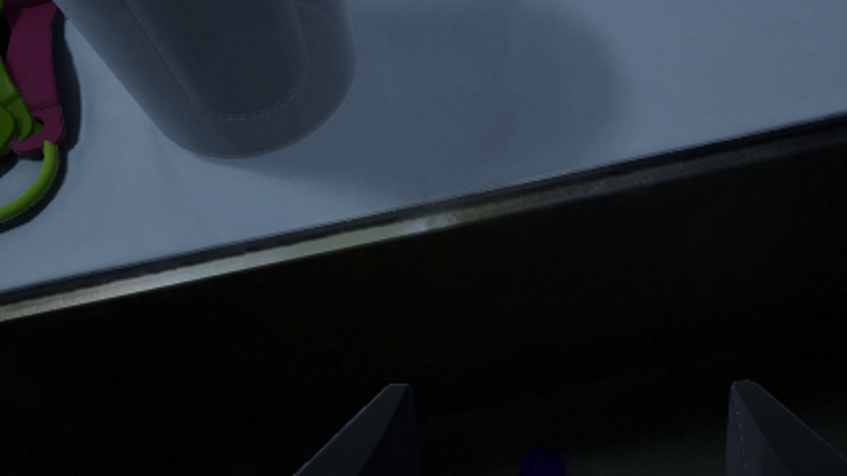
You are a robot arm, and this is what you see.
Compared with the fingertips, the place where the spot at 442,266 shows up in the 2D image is higher.
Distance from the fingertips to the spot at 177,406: 32.5 cm.
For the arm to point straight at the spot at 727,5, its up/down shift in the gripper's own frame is 1.9 cm down.
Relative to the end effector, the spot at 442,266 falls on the left.
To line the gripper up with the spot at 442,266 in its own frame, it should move 4.1 cm left and 10.2 cm down.
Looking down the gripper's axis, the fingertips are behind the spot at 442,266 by 19.3 cm.
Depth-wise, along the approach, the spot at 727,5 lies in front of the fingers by 25.5 cm.
